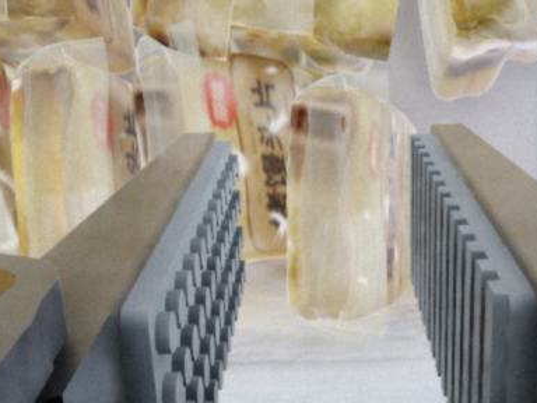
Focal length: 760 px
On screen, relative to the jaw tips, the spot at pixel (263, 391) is lower.
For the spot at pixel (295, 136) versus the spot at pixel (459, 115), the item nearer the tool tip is the spot at pixel (295, 136).
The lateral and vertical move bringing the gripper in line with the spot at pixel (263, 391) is 1.3 cm left and 4.9 cm down.
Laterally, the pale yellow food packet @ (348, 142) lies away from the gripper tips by 0.5 cm right.
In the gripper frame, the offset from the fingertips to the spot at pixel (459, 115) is 4.3 cm right, 1.3 cm down and 13.2 cm forward.
